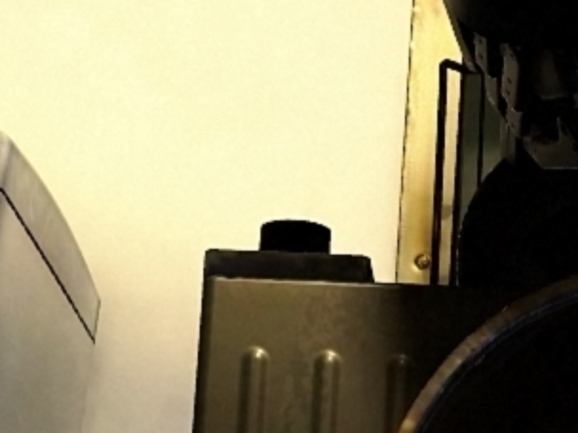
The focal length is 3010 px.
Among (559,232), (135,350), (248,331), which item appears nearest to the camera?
(248,331)

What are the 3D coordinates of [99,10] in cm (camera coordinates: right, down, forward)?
(-9.4, -10.3, 149.7)

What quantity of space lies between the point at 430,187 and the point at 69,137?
0.647ft

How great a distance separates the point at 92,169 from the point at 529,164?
0.298 metres

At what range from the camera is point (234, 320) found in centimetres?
118.9

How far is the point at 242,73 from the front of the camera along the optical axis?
1.483 m

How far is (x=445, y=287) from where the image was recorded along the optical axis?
46.74 inches

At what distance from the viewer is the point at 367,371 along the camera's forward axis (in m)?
1.180

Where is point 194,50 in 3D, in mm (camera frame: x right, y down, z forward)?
(-47, -82, 1488)

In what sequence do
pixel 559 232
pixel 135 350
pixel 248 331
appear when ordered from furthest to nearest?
pixel 135 350 > pixel 559 232 > pixel 248 331

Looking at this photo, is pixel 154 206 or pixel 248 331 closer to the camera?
pixel 248 331

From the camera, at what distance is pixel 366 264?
3.921ft

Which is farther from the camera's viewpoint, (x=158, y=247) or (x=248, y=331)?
(x=158, y=247)

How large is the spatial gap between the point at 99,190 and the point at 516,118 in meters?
0.321

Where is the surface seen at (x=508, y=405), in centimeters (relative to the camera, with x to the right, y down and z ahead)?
(8.5, 7.3, 116.3)

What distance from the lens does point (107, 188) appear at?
4.831 feet

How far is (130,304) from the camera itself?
1457 mm

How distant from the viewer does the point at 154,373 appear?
1.447 meters

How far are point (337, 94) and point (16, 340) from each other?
12.14 inches

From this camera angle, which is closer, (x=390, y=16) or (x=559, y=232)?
(x=559, y=232)

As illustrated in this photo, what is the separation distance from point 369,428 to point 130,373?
294mm

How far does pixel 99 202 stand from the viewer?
1471 millimetres

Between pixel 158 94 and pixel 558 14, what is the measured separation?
401mm
